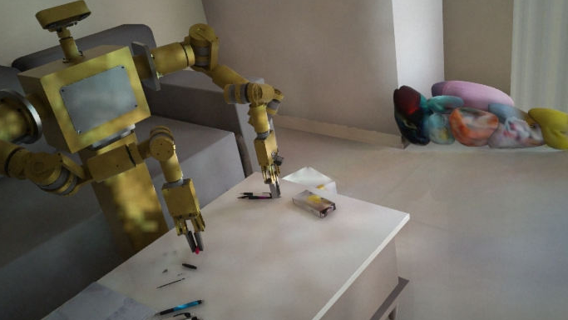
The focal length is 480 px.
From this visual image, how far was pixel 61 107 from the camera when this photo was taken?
57.34 inches

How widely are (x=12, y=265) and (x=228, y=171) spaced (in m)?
0.99

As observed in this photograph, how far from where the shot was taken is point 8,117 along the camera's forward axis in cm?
136.1

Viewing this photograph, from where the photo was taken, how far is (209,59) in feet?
5.87

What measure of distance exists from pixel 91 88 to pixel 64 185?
450mm

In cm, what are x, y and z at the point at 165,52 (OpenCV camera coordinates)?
(-42.2, -38.1, 170.6)

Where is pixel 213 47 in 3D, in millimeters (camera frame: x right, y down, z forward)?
(-259, -411, 1744)

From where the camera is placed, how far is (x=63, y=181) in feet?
3.83

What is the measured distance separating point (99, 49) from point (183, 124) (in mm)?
911

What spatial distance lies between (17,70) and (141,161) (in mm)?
1452

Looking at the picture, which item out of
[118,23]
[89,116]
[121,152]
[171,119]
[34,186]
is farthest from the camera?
[118,23]

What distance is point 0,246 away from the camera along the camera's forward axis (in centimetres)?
174.2

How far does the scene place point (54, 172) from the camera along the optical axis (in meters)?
1.12

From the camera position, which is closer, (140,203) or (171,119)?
(140,203)

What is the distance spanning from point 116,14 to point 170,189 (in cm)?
194.2

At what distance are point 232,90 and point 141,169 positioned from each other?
474 millimetres

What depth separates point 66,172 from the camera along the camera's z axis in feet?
3.84

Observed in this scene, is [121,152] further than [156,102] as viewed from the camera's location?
No

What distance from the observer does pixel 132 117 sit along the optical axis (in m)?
1.64

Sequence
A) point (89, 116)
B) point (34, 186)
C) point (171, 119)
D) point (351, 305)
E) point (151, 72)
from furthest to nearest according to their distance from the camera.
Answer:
point (171, 119) > point (34, 186) > point (151, 72) > point (89, 116) > point (351, 305)

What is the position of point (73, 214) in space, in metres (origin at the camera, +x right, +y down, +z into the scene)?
(-0.813, 0.210, 1.854)

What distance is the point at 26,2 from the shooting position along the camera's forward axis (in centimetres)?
252.2

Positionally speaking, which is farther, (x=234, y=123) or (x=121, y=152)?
(x=234, y=123)
